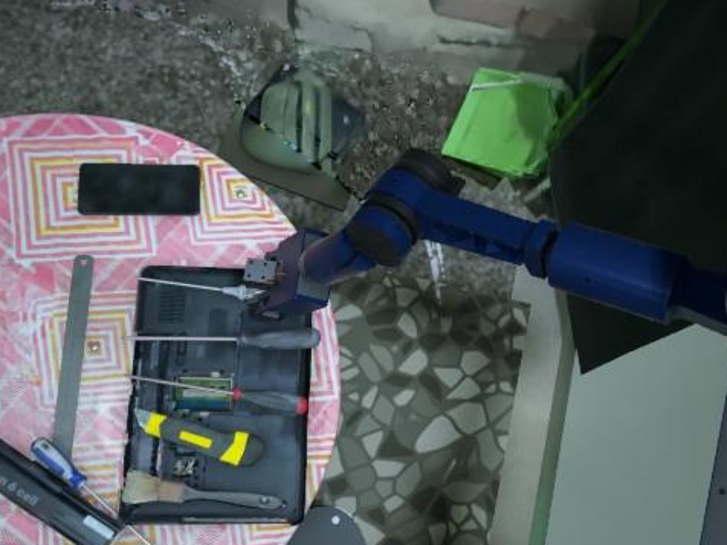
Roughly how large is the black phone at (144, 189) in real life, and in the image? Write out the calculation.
Real size ≈ 16.0 cm
Endpoints: (78, 188), (199, 190)
Apparent size = √((199 − 78)² + (190 − 188)²) = 121 px
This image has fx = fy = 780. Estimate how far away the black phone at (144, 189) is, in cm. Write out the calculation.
Depth = focal length × real size / apparent size = 780 × 16.0 / 121 = 103.1 cm
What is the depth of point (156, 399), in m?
1.015
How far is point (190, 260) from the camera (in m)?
1.074
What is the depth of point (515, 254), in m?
0.702
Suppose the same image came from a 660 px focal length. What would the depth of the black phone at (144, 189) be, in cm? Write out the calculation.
Depth = focal length × real size / apparent size = 660 × 16.0 / 121 = 87.3 cm
